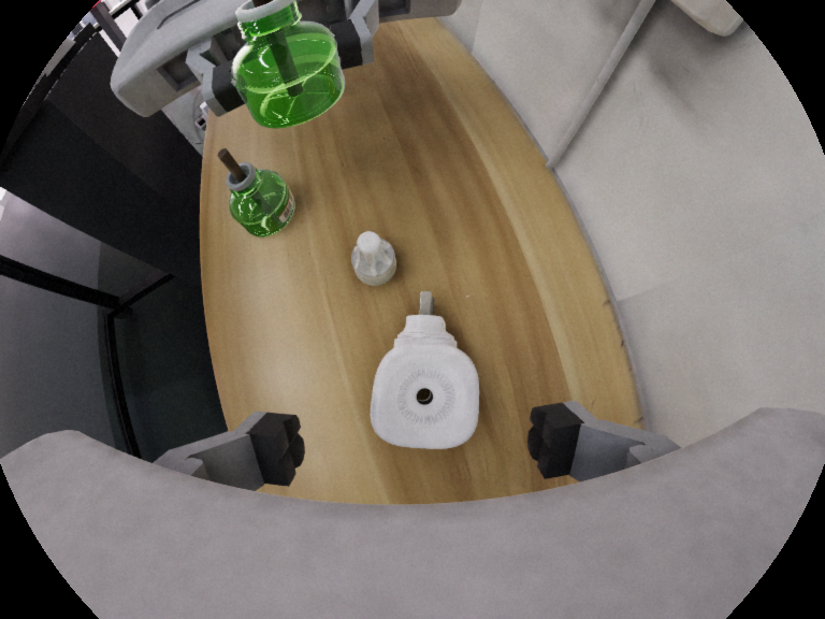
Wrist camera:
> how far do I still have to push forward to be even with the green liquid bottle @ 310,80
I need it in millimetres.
That'd be 11 mm.
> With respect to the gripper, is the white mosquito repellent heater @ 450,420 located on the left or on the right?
The answer is right.
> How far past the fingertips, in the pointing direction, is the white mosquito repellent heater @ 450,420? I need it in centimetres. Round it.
Still 5 cm.
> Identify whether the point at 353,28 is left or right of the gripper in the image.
left
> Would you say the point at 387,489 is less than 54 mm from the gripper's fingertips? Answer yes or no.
No.
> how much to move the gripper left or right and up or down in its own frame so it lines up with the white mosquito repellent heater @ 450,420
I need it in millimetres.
Shift 18 mm right and 25 mm down.
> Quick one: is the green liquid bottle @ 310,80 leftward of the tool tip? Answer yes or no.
Yes.
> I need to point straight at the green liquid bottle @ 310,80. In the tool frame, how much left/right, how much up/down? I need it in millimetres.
Move 38 mm left and 122 mm up.
